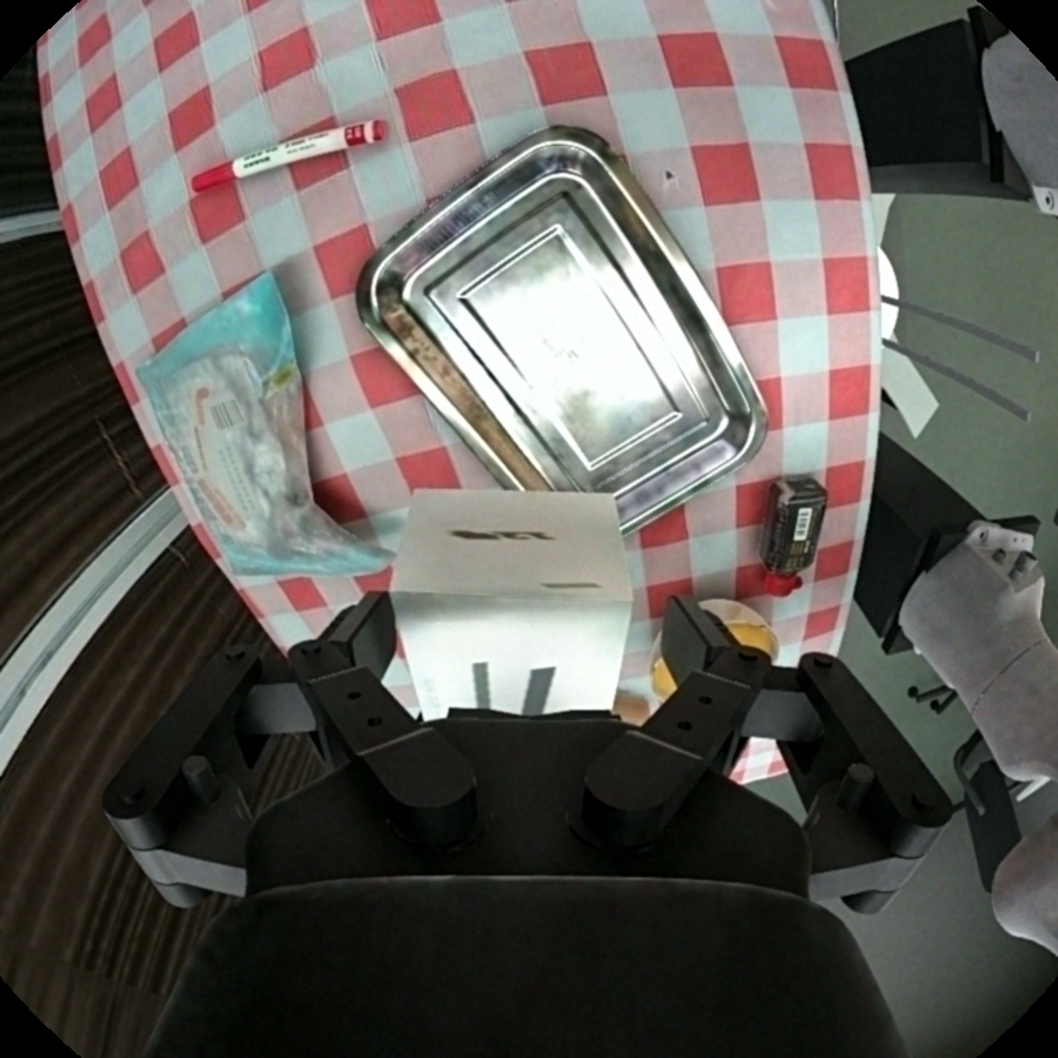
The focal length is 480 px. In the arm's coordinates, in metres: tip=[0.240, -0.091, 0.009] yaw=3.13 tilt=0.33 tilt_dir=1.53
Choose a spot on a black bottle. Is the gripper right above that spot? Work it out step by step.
Black bottle: pixel (790, 536)
Going straight down, the gripper lands at: (530, 568)
Error right in the picture ≈ 0.199 m
Error up in the picture ≈ -0.077 m, ignoring height (the point only appears above the landing spot because of the viewpoint)
Picture right, in the arm's axes = (cos(yaw), sin(yaw)) = (cos(3.13), sin(3.13)) = (-1.000, 0.012)
Picture up, in the arm's axes = (-sin(yaw), cos(yaw)) = (-0.012, -1.000)
Move = error right × picture right + error up × picture up = 0.199 × (-1.000, 0.012) + (-0.077) × (-0.012, -1.000) = (-0.198, 0.079) m
Target = tip + move = (0.240, -0.091) + (-0.198, 0.079) = (0.042, -0.012) m
Distance to move = √((-0.198)² + 0.079²) = 0.213 m
Lined up (within 0.02 m)? 0.213 ≥ 0.02, so no
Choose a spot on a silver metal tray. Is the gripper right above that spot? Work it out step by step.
Silver metal tray: pixel (564, 358)
Going straight down, the gripper lands at: (530, 568)
Error right in the picture ≈ 0.019 m
Error up in the picture ≈ 0.037 m
Picture right, in the arm's axes = (cos(yaw), sin(yaw)) = (cos(3.13), sin(3.13)) = (-1.000, 0.012)
Picture up, in the arm's axes = (-sin(yaw), cos(yaw)) = (-0.012, -1.000)
Move = error right × picture right + error up × picture up = 0.019 × (-1.000, 0.012) + 0.037 × (-0.012, -1.000) = (-0.019, -0.037) m
Target = tip + move = (0.240, -0.091) + (-0.019, -0.037) = (0.221, -0.128) m
Distance to move = √((-0.019)² + (-0.037)²) = 0.042 m
Lined up (within 0.02 m)? 0.042 ≥ 0.02, so no
